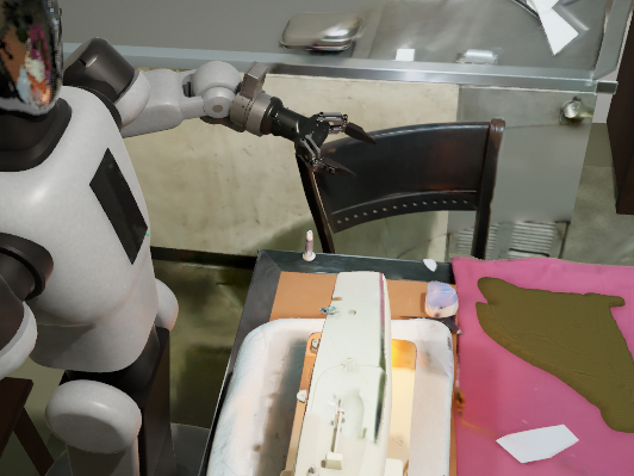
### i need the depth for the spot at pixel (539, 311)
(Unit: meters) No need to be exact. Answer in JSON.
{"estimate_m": 1.5}

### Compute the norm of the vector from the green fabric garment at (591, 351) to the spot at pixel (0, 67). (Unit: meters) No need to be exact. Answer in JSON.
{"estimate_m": 1.0}

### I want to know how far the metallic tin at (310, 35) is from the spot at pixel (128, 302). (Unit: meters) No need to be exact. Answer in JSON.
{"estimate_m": 1.1}

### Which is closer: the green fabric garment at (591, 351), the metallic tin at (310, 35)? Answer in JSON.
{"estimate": "green fabric garment"}

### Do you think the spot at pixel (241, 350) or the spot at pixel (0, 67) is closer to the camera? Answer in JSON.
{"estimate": "spot at pixel (0, 67)"}

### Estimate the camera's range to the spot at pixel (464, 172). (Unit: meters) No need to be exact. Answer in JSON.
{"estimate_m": 1.7}

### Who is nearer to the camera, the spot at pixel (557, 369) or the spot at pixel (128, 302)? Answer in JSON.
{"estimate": "spot at pixel (128, 302)"}

